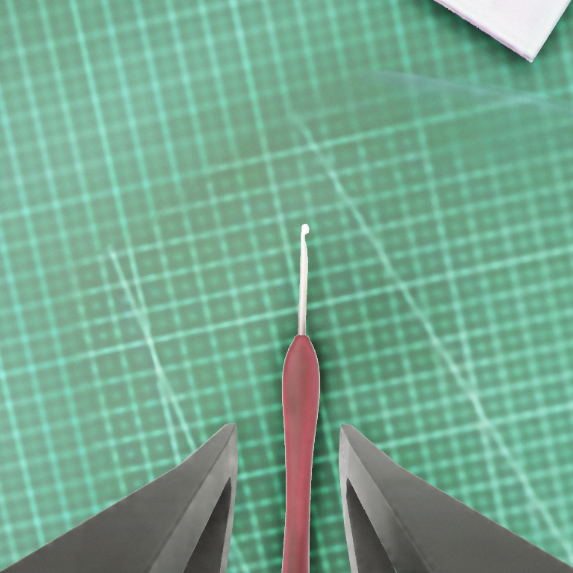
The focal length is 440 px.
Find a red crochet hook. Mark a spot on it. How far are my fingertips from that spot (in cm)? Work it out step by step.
Where the fingertips would meet: pixel (288, 442), depth ≈ 12.5 cm
Red crochet hook: pixel (298, 368), depth ≈ 13.5 cm
Ahead = object depth − fingertip depth = 13.5 − 12.5 = 1.0 cm
Right of the fingertips ≈ 0.3 cm
Down from the fingertips ≈ -1.9 cm
Total distance = √(ahead² + right² + down²) = √(1.0² + 0.3² + (-1.9)²) = 2.2 cm
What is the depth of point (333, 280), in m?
0.14
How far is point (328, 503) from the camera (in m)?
0.14
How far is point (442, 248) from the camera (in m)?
0.14
